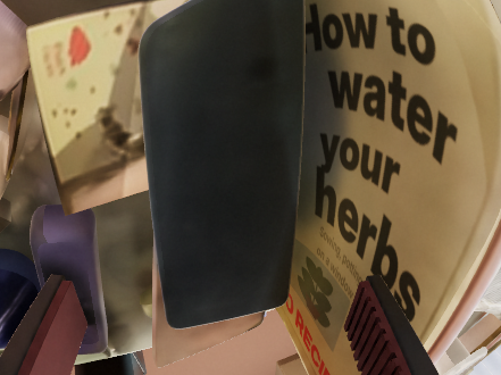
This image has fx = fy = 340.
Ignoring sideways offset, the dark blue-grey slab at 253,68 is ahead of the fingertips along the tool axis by 0.031 m.
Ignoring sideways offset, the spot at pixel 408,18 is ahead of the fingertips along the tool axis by 0.013 m.
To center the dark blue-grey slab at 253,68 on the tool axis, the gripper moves 0.013 m to the right and 0.064 m up.
